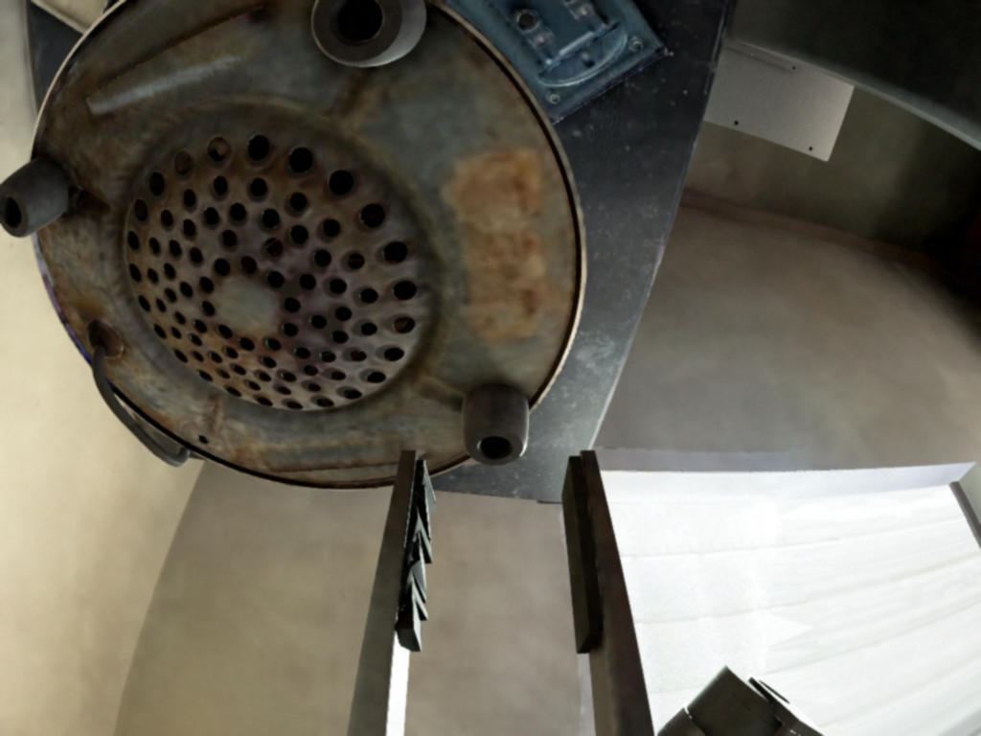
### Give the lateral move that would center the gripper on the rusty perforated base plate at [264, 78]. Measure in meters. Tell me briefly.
0.053 m left.

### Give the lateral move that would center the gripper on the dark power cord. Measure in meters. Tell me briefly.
0.137 m left.

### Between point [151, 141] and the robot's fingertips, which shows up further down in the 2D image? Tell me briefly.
The robot's fingertips are further down in the 2D image.

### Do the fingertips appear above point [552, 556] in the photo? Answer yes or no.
Yes.

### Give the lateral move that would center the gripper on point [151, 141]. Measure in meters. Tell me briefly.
0.091 m left.

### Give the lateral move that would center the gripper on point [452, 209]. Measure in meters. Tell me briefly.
0.011 m left.

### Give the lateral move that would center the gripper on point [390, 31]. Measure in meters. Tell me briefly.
0.020 m left.

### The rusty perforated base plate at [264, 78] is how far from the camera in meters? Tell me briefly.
I'd say 0.090 m.

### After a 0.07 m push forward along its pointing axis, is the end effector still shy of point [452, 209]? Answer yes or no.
No.

